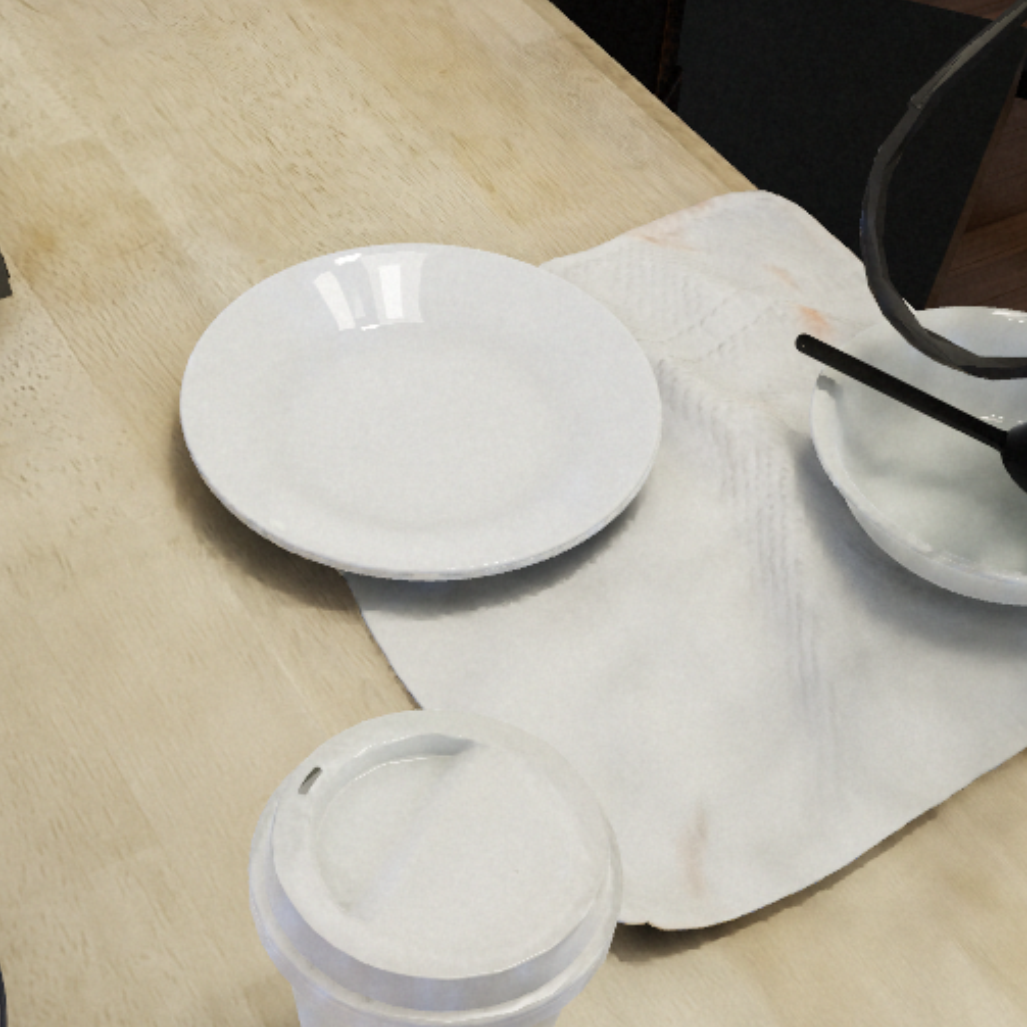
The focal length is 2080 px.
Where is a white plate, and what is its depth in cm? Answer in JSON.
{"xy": [470, 366], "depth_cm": 78.3}
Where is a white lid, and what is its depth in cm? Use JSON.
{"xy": [382, 852], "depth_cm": 49.9}
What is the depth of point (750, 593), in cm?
70.5
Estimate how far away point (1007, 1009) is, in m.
0.599
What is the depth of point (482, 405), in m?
0.768
